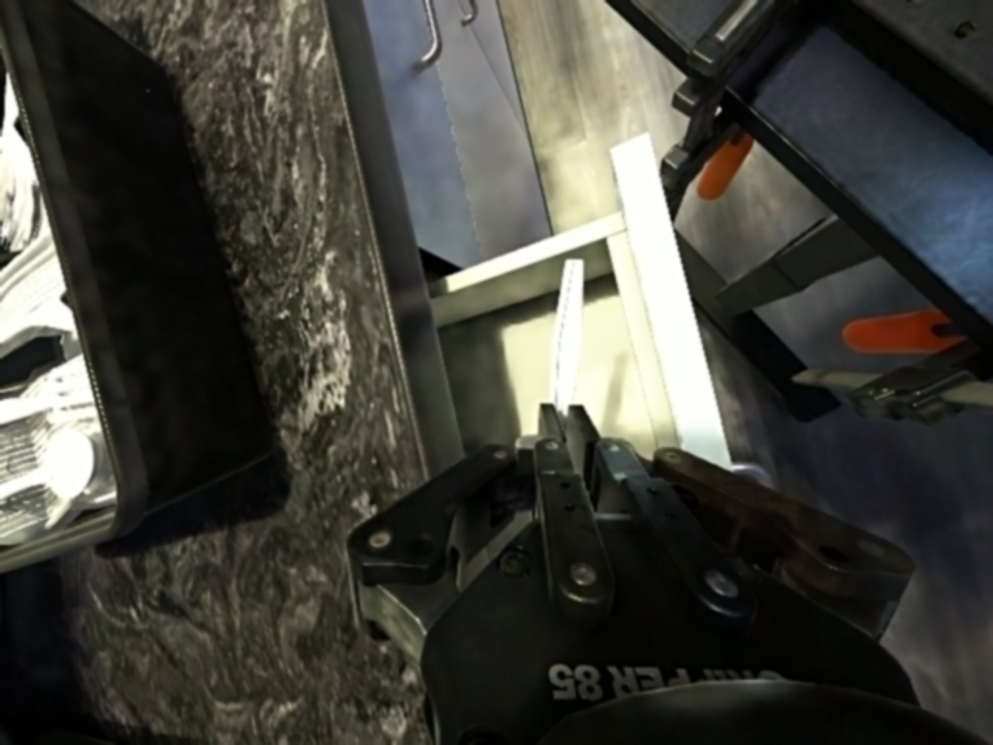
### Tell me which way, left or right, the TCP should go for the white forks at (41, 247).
Should be left.

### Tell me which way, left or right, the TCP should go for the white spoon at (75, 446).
Should be left.

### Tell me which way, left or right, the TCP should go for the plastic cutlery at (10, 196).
Should be left.

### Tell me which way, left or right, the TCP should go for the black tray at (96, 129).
Should be left.

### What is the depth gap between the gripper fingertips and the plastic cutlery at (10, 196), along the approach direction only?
12.6 cm.

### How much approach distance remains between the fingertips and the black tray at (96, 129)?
The black tray at (96, 129): 5.7 cm.

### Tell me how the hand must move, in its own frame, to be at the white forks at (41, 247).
Move the gripper 31.7 cm left, 8.0 cm up and 8.0 cm forward.

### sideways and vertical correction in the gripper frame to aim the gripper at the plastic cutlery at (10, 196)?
The sideways and vertical offset from the gripper's axis to the plastic cutlery at (10, 196) is 38.3 cm left and 11.5 cm up.

